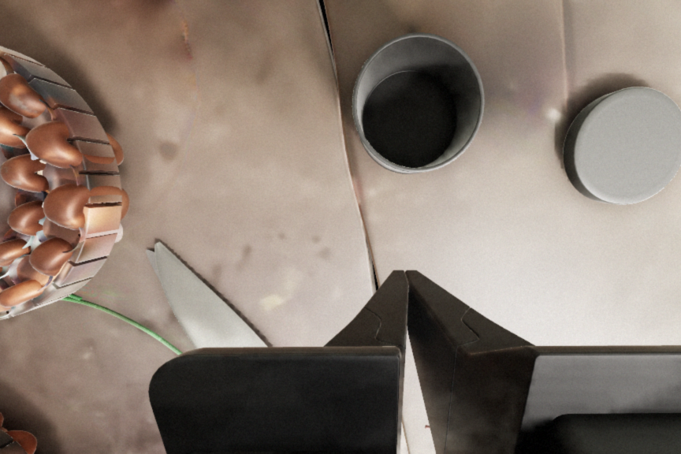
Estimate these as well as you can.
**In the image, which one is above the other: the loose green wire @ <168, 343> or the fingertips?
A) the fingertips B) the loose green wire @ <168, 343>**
A

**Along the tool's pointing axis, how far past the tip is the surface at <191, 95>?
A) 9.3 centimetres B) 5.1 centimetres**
A

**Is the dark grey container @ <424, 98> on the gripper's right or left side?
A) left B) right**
B

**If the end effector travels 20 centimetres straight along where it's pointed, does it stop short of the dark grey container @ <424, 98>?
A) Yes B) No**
B

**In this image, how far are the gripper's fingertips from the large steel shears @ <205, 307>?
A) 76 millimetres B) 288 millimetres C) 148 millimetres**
C

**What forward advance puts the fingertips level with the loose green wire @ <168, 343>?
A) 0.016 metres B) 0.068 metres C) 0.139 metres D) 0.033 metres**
B

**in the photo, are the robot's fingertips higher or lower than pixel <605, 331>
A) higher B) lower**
A

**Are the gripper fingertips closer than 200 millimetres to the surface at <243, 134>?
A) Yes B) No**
A

